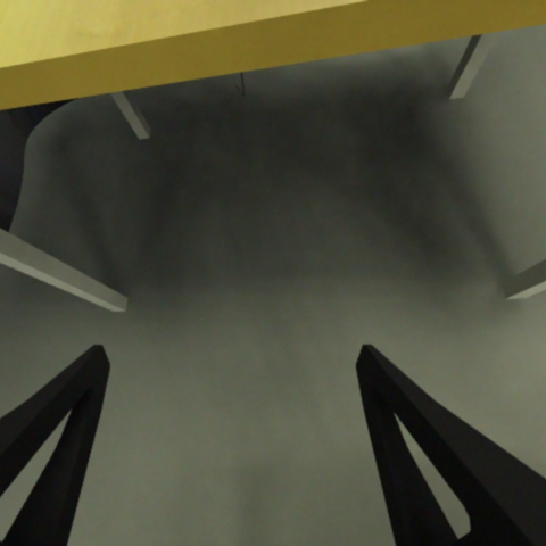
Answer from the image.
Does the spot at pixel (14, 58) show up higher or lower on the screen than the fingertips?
higher
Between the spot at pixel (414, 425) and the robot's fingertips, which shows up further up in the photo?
the robot's fingertips
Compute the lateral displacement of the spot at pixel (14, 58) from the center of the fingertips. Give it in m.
left: 0.124 m
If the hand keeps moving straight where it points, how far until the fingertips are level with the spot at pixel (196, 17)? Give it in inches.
5.1 in
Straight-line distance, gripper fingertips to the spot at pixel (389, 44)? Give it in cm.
17.4 cm
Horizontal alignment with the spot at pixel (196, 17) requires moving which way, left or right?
left
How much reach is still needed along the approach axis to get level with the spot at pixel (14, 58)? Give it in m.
0.136 m
